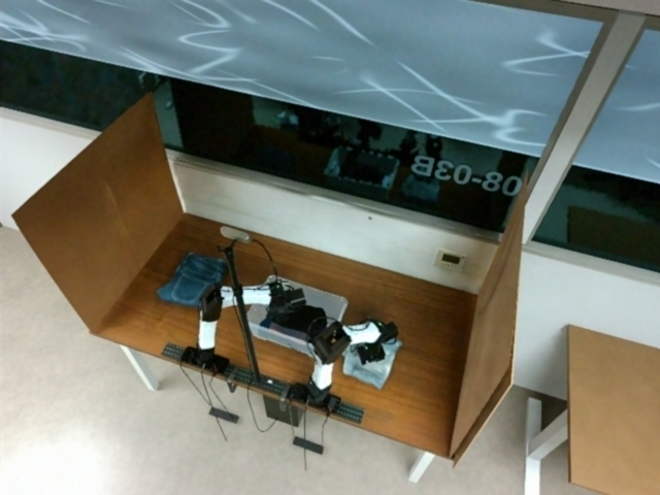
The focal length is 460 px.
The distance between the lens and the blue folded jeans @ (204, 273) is 2.25 meters.
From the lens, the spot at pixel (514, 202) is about 1.86 meters away.
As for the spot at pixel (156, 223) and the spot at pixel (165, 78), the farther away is the spot at pixel (156, 223).
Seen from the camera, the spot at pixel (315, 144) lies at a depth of 1.98 meters.
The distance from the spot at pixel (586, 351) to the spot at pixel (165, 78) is 2.22 meters.
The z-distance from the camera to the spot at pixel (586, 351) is 2.08 meters.
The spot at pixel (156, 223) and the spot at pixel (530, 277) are 1.81 meters apart.
